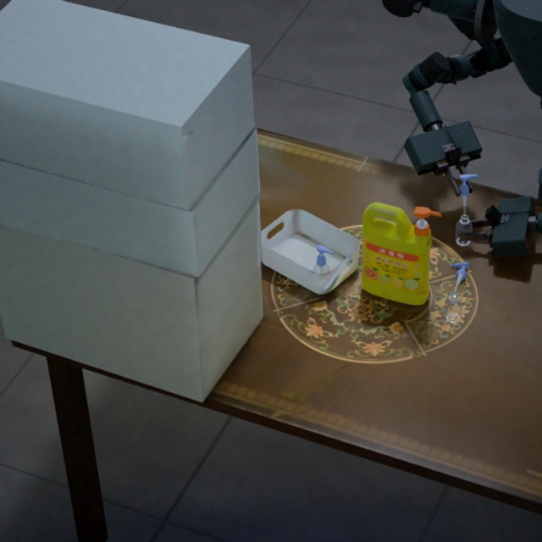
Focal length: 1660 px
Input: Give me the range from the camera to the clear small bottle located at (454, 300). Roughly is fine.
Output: 3.5 meters
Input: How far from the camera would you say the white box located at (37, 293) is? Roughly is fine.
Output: 3.4 meters
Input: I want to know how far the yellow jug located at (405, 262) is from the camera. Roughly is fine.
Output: 3.5 meters
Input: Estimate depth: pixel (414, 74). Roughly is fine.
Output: 3.7 meters
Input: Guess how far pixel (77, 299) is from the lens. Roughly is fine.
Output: 3.3 meters
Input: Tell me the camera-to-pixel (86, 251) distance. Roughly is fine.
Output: 3.2 meters
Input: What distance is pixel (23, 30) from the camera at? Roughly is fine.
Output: 3.1 meters
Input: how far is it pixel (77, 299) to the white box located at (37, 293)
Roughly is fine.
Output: 0.1 meters
